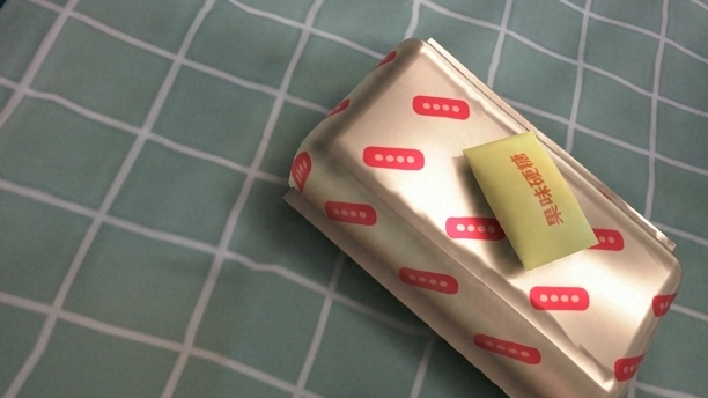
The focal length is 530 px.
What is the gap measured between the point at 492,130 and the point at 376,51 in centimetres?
8.7

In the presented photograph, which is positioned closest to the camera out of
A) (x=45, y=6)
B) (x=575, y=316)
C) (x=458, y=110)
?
(x=575, y=316)

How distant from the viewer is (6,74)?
219 mm

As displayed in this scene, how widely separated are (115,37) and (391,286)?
161mm

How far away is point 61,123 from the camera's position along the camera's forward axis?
0.219 meters

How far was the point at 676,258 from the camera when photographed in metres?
0.202

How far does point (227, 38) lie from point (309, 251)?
0.108 meters

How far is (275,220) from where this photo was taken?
22.5cm

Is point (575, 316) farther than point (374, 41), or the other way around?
point (374, 41)

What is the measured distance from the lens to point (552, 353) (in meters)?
0.181

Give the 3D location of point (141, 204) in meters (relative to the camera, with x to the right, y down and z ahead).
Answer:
(-0.085, 0.002, 0.217)

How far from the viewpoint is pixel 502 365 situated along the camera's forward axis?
204mm

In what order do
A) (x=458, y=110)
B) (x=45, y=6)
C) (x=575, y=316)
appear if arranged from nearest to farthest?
(x=575, y=316), (x=458, y=110), (x=45, y=6)

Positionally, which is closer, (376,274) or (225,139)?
(376,274)

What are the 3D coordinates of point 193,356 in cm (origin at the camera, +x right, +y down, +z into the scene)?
(-6.0, 6.0, 20.1)

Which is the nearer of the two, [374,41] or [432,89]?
[432,89]

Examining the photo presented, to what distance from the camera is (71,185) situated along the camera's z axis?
0.213m

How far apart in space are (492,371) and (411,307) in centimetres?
4.1

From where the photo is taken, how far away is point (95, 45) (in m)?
0.233

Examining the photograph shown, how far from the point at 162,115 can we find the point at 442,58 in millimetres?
121

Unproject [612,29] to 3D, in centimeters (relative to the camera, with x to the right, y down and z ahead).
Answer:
(14.9, -9.7, 29.8)

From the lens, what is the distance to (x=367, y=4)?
10.69 inches

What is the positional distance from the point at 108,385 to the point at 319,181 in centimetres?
10.6
